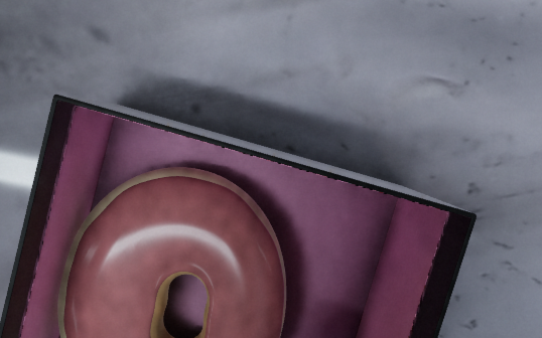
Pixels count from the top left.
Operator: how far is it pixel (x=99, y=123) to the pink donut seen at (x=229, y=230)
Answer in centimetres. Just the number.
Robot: 6
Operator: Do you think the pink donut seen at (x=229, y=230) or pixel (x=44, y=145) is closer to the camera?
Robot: pixel (x=44, y=145)
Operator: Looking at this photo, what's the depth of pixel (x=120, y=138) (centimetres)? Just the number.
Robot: 23
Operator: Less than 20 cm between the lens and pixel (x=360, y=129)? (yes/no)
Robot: no
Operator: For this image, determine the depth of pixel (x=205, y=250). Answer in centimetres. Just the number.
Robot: 21
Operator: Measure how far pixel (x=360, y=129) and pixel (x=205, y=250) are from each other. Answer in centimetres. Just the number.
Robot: 8
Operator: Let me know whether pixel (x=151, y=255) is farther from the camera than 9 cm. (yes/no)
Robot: yes
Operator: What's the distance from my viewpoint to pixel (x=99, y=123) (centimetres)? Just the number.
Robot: 21
